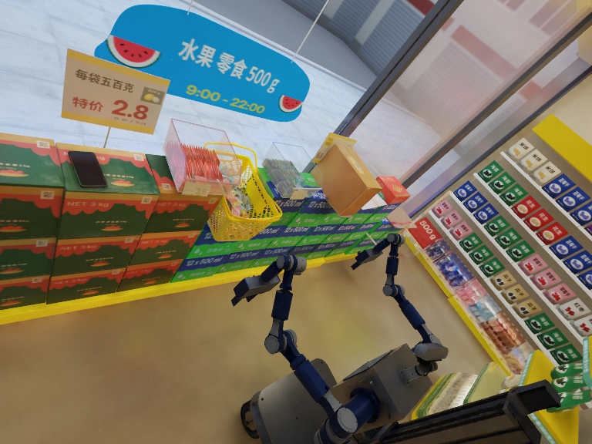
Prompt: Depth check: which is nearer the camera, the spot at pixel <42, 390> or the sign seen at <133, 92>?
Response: the sign seen at <133, 92>

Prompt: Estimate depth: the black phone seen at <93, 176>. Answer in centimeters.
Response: roughly 101 cm

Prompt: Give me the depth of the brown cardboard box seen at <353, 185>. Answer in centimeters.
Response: roughly 174 cm

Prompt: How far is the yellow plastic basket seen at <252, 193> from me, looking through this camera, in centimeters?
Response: roughly 167 cm

